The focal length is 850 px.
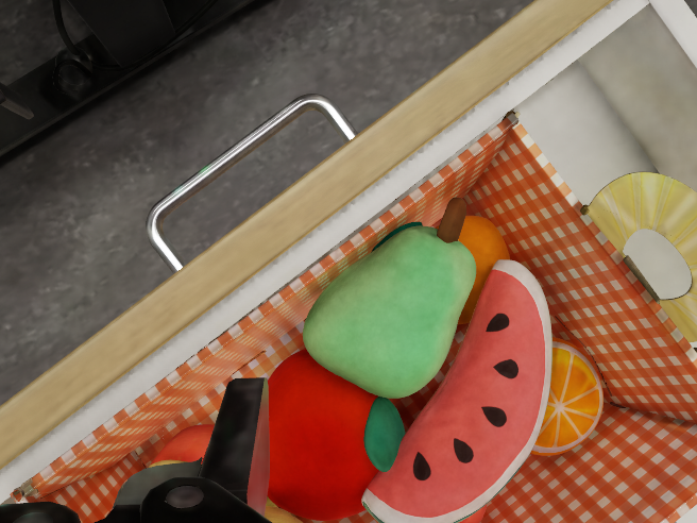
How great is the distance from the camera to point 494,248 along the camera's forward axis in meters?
0.41

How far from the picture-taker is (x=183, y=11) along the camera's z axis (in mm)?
1059

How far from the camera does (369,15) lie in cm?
117.2

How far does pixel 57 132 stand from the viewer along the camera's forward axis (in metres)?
1.13

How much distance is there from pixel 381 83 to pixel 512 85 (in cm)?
82.9

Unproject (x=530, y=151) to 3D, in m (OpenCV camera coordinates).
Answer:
(0.078, -0.047, 0.364)

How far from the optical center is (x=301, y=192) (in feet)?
1.07

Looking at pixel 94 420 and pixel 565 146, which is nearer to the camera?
pixel 94 420

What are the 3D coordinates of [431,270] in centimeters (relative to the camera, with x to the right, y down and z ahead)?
(3.5, 0.4, 36.1)

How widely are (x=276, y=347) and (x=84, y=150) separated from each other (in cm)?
78.4

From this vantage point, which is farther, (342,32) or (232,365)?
(342,32)

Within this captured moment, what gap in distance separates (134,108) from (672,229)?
0.91 metres

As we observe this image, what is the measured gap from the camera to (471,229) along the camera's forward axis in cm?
41.3

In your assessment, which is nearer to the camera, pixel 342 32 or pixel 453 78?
pixel 453 78

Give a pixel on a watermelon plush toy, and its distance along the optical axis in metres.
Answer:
(511, 384), 0.385 metres

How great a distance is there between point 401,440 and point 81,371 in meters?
0.14

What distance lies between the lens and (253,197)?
3.813ft

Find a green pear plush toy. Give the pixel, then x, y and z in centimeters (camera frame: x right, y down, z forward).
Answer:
(410, 326), at (2.6, 2.8, 36.2)

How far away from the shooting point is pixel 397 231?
0.38 m
